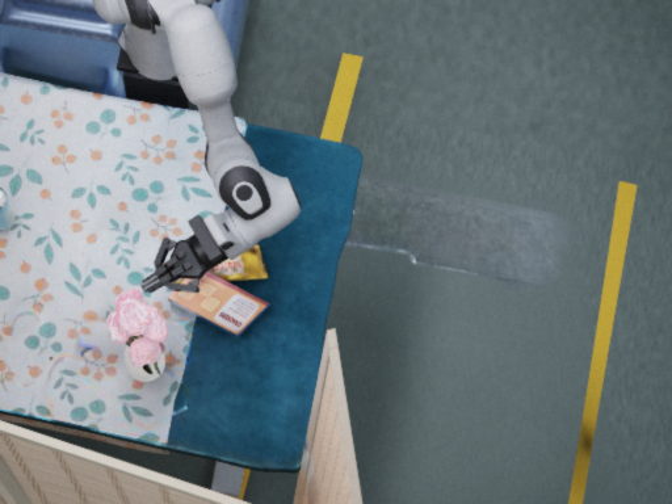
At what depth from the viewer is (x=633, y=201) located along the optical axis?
5398mm

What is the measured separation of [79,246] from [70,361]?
24.9 cm

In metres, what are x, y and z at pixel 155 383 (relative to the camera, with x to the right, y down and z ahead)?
(-0.370, 0.270, 4.430)

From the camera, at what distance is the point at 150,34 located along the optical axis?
4435 mm

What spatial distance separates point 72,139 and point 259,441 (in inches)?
30.12

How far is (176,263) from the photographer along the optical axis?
4.18 meters

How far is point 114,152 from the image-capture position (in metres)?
4.58

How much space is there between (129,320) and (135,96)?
2.489 feet

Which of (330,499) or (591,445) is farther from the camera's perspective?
(591,445)

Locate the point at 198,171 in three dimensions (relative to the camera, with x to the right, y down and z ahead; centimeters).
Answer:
(-29.0, -17.1, 457.4)

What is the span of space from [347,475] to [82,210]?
1.24 meters

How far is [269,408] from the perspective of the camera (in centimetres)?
442.3

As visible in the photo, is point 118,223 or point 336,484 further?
point 118,223

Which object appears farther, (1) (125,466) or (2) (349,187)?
(2) (349,187)

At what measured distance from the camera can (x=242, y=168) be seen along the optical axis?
408.3 cm

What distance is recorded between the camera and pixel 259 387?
4.44 meters

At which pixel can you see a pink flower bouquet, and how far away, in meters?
[146,324], 4.157 meters

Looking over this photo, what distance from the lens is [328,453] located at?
12.510 ft
